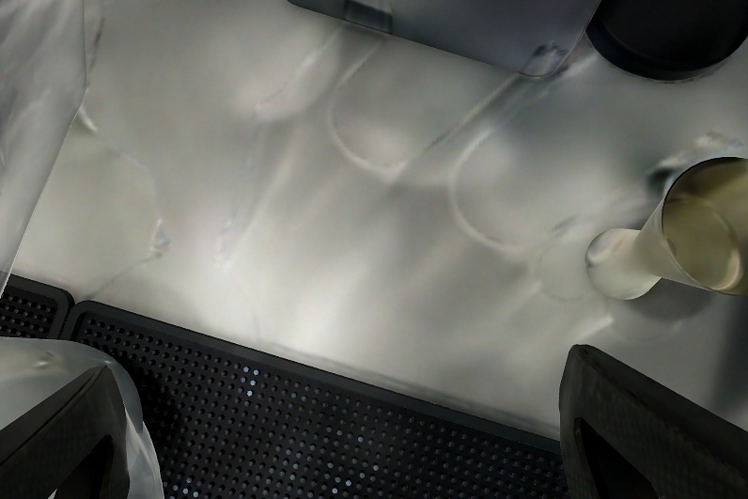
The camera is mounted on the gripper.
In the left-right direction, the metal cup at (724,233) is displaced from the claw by 20.0 centimeters to the right.
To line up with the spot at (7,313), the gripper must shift left.
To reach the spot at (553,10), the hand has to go right.
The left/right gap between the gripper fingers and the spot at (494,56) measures 11.2 centimeters to the right.
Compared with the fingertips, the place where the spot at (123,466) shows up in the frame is lower.
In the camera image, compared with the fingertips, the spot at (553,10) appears higher.
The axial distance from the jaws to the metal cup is 16.9 centimeters.
